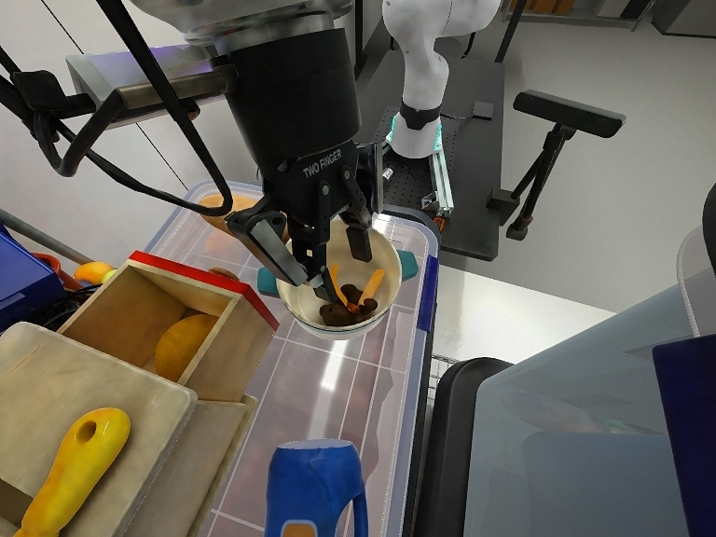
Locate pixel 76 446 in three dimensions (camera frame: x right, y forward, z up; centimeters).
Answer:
(-13.6, 12.2, -8.6)

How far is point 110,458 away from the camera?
12.5 centimetres

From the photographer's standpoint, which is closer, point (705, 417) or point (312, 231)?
point (705, 417)

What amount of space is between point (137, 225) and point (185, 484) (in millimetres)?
984

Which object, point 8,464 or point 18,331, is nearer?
point 8,464

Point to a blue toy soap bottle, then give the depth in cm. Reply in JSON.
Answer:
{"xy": [315, 504], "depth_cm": 16.9}

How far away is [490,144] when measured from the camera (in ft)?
3.046

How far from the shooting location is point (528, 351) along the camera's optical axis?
1.253m

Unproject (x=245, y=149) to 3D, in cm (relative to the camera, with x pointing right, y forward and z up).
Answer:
(-59.2, 132.4, 62.7)

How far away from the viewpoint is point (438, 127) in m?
0.748

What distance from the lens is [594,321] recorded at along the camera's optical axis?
52.22 inches

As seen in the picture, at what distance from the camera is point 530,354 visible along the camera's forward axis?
1.244 metres

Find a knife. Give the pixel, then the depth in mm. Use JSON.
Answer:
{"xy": [94, 452], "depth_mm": 121}

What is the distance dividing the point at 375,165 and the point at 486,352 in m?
1.309

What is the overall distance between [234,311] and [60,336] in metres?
0.108

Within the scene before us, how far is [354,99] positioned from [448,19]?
0.612 meters

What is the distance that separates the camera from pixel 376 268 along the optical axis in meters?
0.313

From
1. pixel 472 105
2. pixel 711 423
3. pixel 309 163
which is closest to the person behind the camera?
pixel 711 423

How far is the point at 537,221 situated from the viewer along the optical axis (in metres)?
1.671
